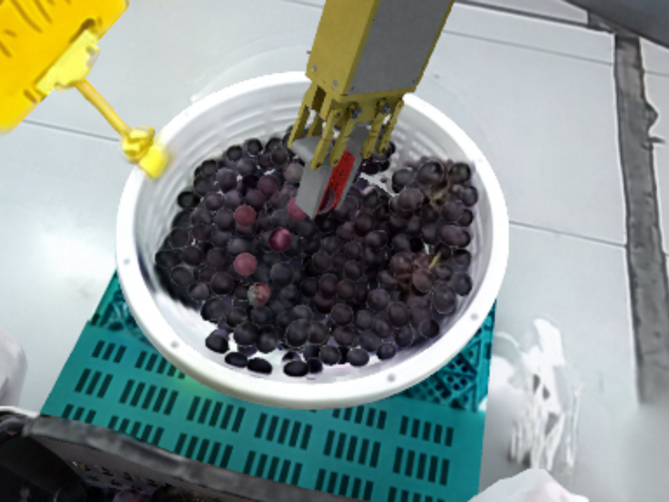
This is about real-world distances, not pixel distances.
- Could you work out the distance between the spot at (6, 281) and the spot at (178, 122)?
- approximately 90.3cm
- In this picture, how far from the camera is the spot at (49, 89)?
- approximately 57.4cm
- What's the as-the-crow-flies distance from the spot at (469, 203) to the spot at (490, 326)?
- approximately 30.8cm
- Is the spot at (490, 326) or is the spot at (178, 122) the farther one from the camera?
- the spot at (490, 326)
- Find the real distance, not the image one, between the spot at (49, 89) and the spot at (664, 375).
- approximately 134.9cm
- Who's closer to the camera, the spot at (469, 203) or the spot at (635, 307)?
- the spot at (469, 203)
- So how far away from us is the spot at (664, 375) in this picture?
- approximately 130.9cm
